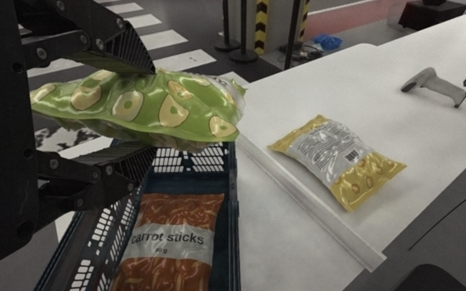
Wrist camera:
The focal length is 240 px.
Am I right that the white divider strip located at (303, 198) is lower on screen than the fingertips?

yes

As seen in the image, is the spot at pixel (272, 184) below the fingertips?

yes

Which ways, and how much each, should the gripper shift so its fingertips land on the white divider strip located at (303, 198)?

178 mm right; 175 mm down; 284 mm forward

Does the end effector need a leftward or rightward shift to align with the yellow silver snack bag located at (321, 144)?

right

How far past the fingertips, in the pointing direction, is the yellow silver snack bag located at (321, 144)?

346 mm

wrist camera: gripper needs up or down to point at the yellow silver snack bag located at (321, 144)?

down

